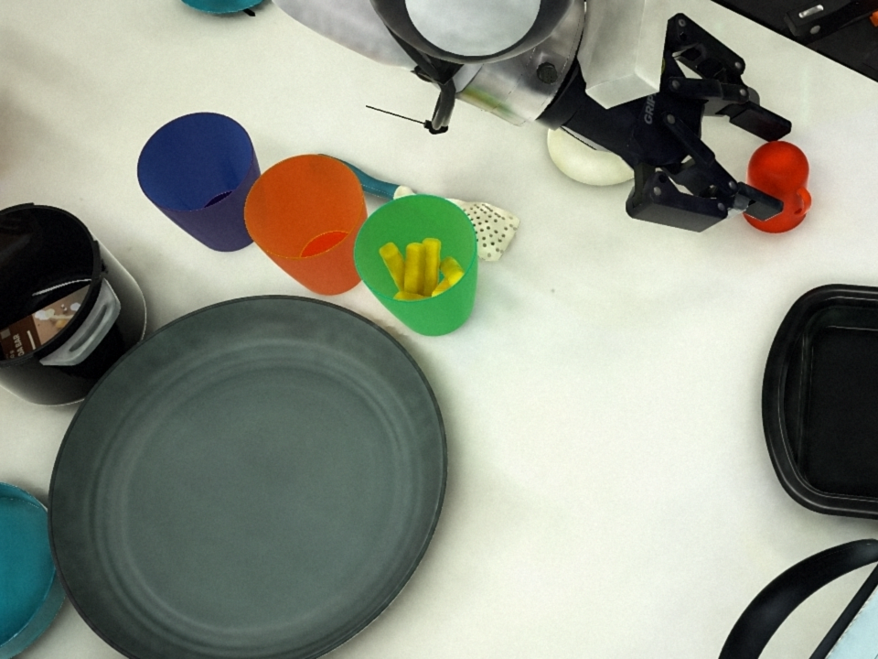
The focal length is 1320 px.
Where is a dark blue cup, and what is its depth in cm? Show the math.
Pixel: (206, 188)
Edges: (192, 235), (205, 111)
Size in the image = √((205 − 192)² + (235 − 111)²) = 125 px
Real size ≈ 8.3 cm
Depth = focal length × real size ÷ size in the image = 1320 × 8.3 ÷ 125 = 87.6 cm
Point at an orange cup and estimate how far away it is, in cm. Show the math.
Pixel: (318, 198)
Edges: (299, 282), (311, 153)
Size in the image = √((311 − 299)² + (282 − 153)²) = 130 px
Real size ≈ 8.4 cm
Depth = focal length × real size ÷ size in the image = 1320 × 8.4 ÷ 130 = 85.3 cm
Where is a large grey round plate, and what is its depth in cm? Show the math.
Pixel: (325, 447)
Edges: (51, 476), (447, 476)
Size in the image = 447 − 51 = 396 px
Real size ≈ 24.8 cm
Depth = focal length × real size ÷ size in the image = 1320 × 24.8 ÷ 396 = 82.7 cm
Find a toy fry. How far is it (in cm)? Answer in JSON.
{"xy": [412, 274], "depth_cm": 86.4}
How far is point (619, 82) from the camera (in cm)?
69.9
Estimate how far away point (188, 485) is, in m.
0.84
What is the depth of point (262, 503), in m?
0.83
